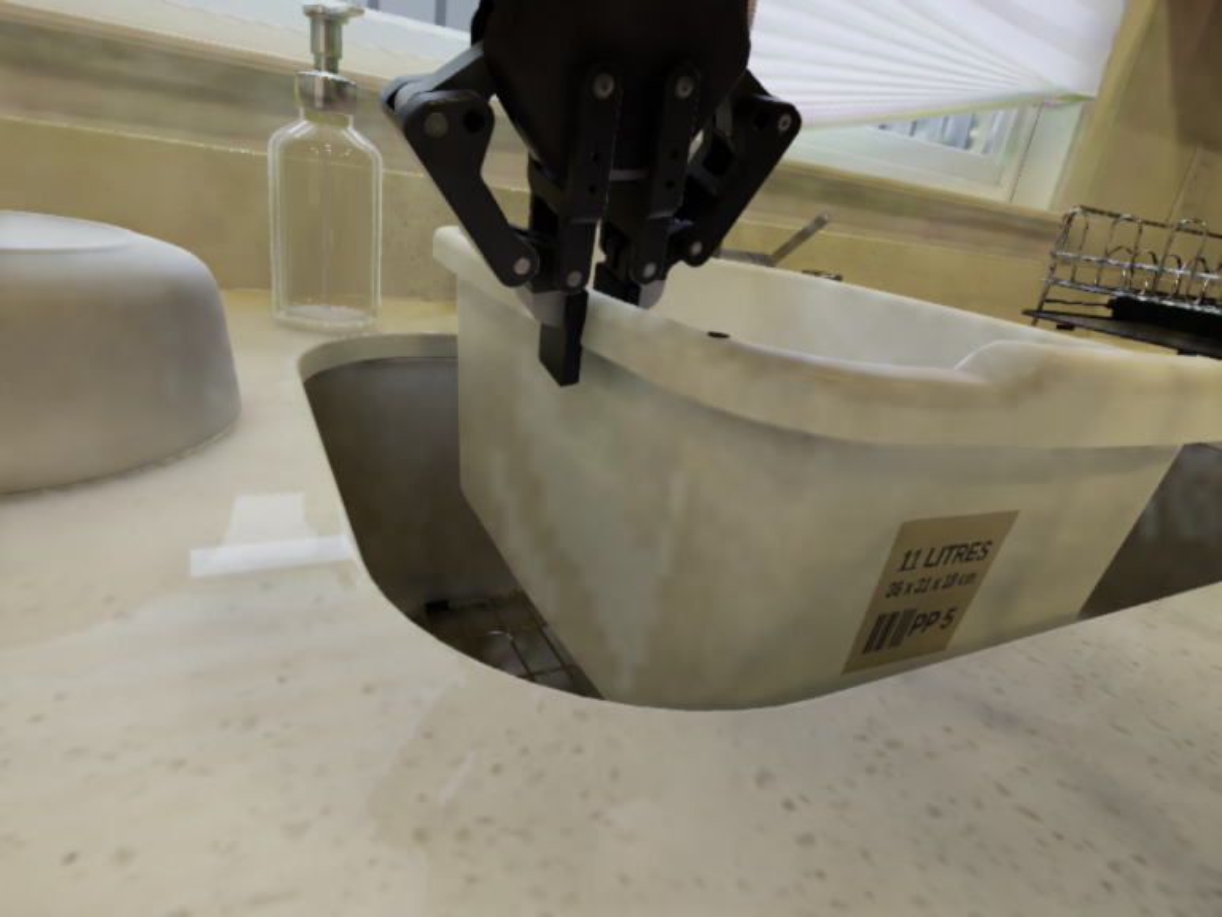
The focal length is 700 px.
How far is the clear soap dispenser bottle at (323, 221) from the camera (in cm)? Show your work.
Physical size ≈ 13.4 cm
Opposite edges: (319, 332), (328, 113)
Apparent size = sqrt((328 - 319)^2 + (332 - 113)^2) = 219 px
Depth = focal length * physical size / apparent size = 700 * 13.4 / 219 = 42.8 cm
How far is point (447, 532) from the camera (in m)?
0.572
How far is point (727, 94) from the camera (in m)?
0.214
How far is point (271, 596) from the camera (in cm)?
18.9
